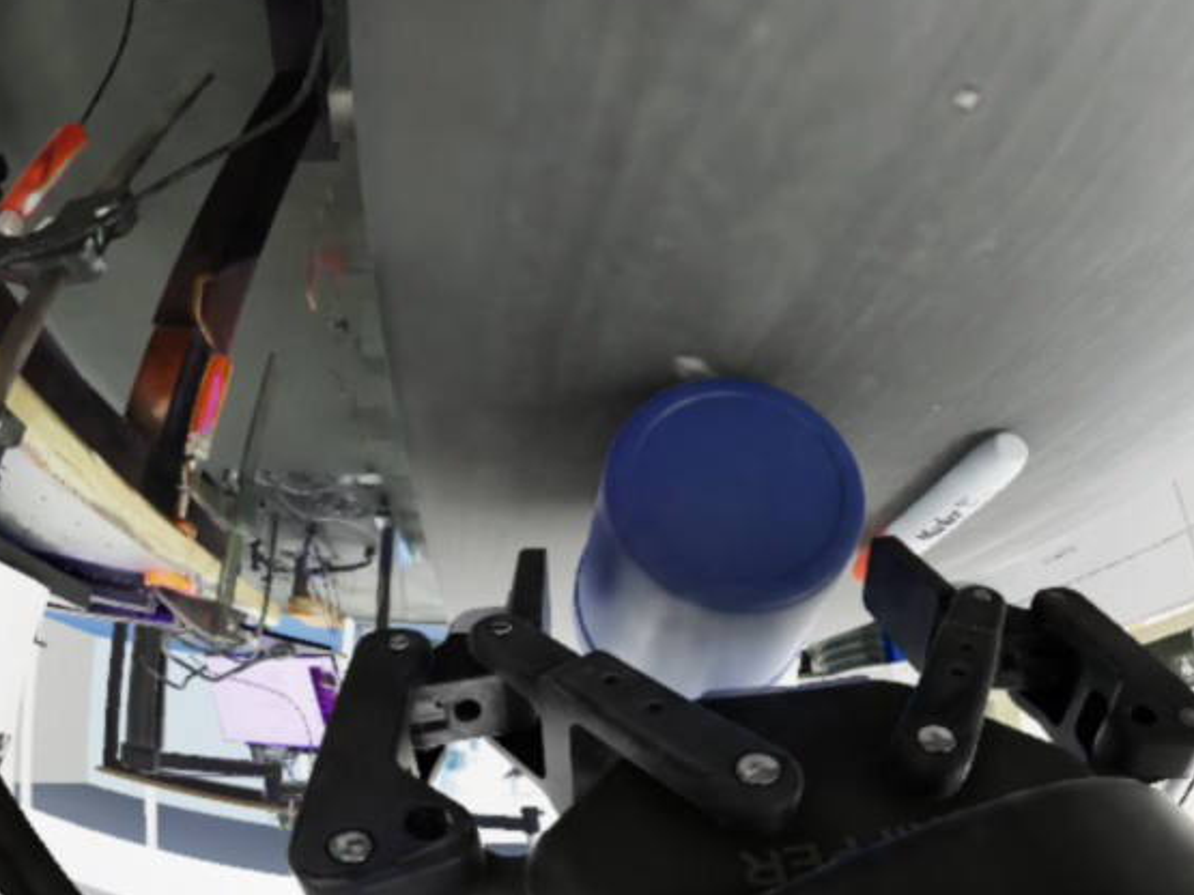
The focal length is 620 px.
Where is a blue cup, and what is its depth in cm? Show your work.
Pixel: (683, 526)
Endpoints: (600, 485), (834, 587)
Size in the image = sqrt((834 - 600)^2 + (587 - 485)^2) = 255 px
Physical size ≈ 5.0 cm
Distance from the camera = focal length * physical size / size in the image = 620 * 5.0 / 255 = 12.2 cm
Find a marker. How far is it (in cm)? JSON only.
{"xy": [928, 528], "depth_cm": 22.0}
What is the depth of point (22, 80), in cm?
56.9
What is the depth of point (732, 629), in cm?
11.6
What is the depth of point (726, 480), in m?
0.125
